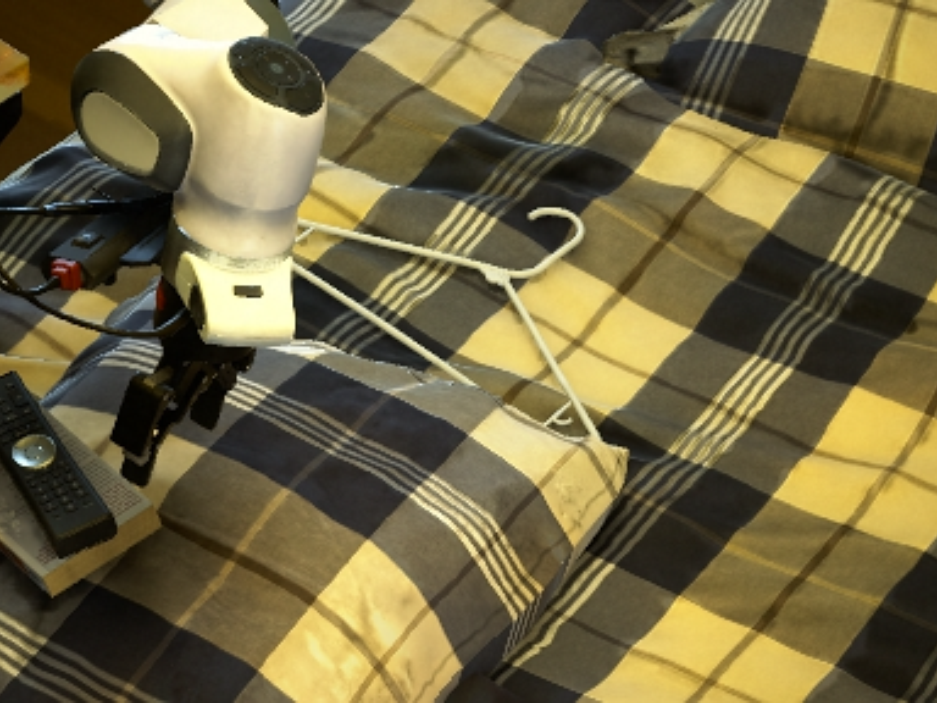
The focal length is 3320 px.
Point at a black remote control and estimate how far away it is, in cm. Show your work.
Pixel: (10, 406)
Edge pixels: (12, 481), (65, 446)
Apparent size = sqrt((65 - 12)**2 + (481 - 446)**2) = 64 px
True size ~ 4.9 cm
Depth = focal length * true size / apparent size = 3320 * 4.9 / 64 = 254.2 cm
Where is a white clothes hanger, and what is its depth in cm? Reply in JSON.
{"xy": [489, 269], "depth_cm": 300.8}
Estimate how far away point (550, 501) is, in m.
2.706
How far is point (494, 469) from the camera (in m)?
2.686
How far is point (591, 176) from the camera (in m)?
3.125
